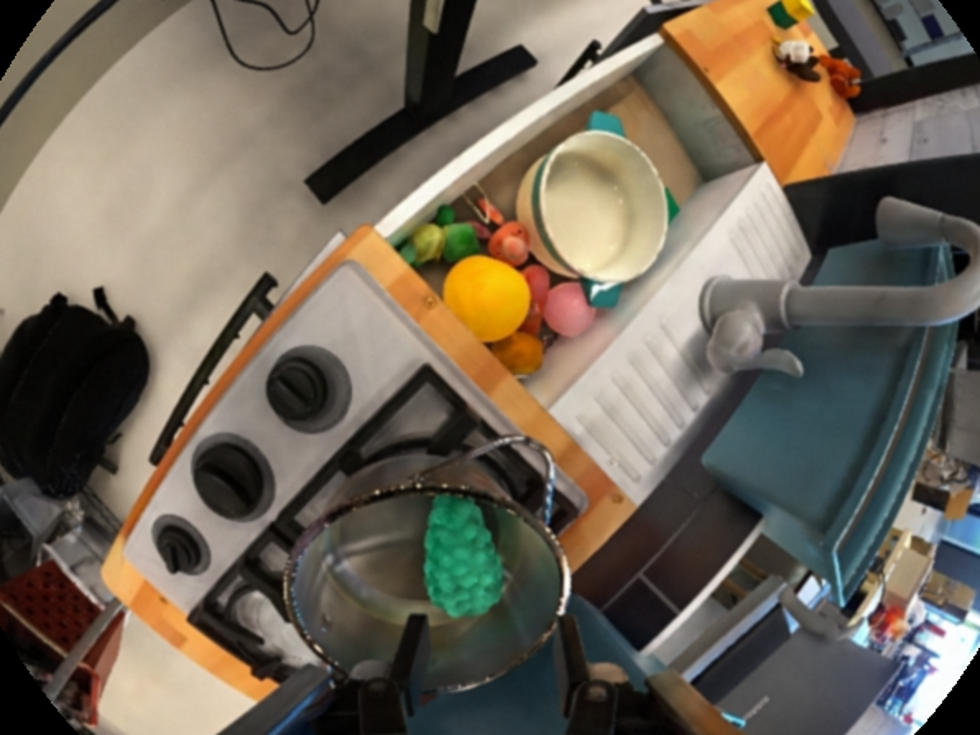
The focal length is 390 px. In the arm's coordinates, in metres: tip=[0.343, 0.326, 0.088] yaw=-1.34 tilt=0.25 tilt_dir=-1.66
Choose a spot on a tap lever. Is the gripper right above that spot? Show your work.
Tap lever: pixel (786, 362)
Where the gripper would land: (467, 556)
Error right in the image ≈ 0.174 m
Error up in the image ≈ 0.094 m
Image right, in the arm's axes = (cos(yaw), sin(yaw)) = (cos(-1.34), sin(-1.34)) = (0.229, -0.973)
Image up, in the arm's axes = (-sin(yaw), cos(yaw)) = (0.973, 0.229)
Move = error right · image right + error up · image up = 0.174 · (0.229, -0.973) + 0.094 · (0.973, 0.229) = (0.131, -0.148) m
Goal = tip + move = (0.343, 0.326) + (0.131, -0.148) = (0.474, 0.178) m
Distance to move = √(0.131² + (-0.148)²) = 0.198 m
Lined up (within 0.02 m)? 0.198 ≥ 0.02, so no
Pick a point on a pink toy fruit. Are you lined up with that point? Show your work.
Pink toy fruit: pixel (573, 316)
Where the gripper would land: (467, 556)
Error right in the image ≈ 0.105 m
Error up in the image ≈ 0.116 m
Image right, in the arm's axes = (cos(yaw), sin(yaw)) = (cos(-1.34), sin(-1.34)) = (0.229, -0.973)
Image up, in the arm's axes = (-sin(yaw), cos(yaw)) = (0.973, 0.229)
Move = error right · image right + error up · image up = 0.105 · (0.229, -0.973) + 0.116 · (0.973, 0.229) = (0.137, -0.076) m
Goal = tip + move = (0.343, 0.326) + (0.137, -0.076) = (0.480, 0.250) m
Distance to move = √(0.137² + (-0.076)²) = 0.157 m
Lined up (within 0.02 m)? 0.157 ≥ 0.02, so no
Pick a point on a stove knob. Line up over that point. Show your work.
Stove knob: pixel (296, 397)
Where the gripper would land: (467, 556)
Error right in the image ≈ -0.080 m
Error up in the image ≈ 0.077 m
Image right, in the arm's axes = (cos(yaw), sin(yaw)) = (cos(-1.34), sin(-1.34)) = (0.229, -0.973)
Image up, in the arm's axes = (-sin(yaw), cos(yaw)) = (0.973, 0.229)
Move = error right · image right + error up · image up = -0.080 · (0.229, -0.973) + 0.077 · (0.973, 0.229) = (0.057, 0.095) m
Goal = tip + move = (0.343, 0.326) + (0.057, 0.095) = (0.400, 0.421) m
Distance to move = √(0.057² + 0.095²) = 0.111 m
Lined up before moving (within 0.02 m)? 0.111 ≥ 0.02, so no
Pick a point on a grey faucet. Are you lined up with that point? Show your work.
Grey faucet: pixel (799, 308)
Where the gripper would land: (467, 556)
Error right in the image ≈ 0.204 m
Error up in the image ≈ 0.125 m
Image right, in the arm's axes = (cos(yaw), sin(yaw)) = (cos(-1.34), sin(-1.34)) = (0.229, -0.973)
Image up, in the arm's axes = (-sin(yaw), cos(yaw)) = (0.973, 0.229)
Move = error right · image right + error up · image up = 0.204 · (0.229, -0.973) + 0.125 · (0.973, 0.229) = (0.168, -0.170) m
Goal = tip + move = (0.343, 0.326) + (0.168, -0.170) = (0.511, 0.156) m
Distance to move = √(0.168² + (-0.170)²) = 0.239 m
Lined up (within 0.02 m)? 0.239 ≥ 0.02, so no
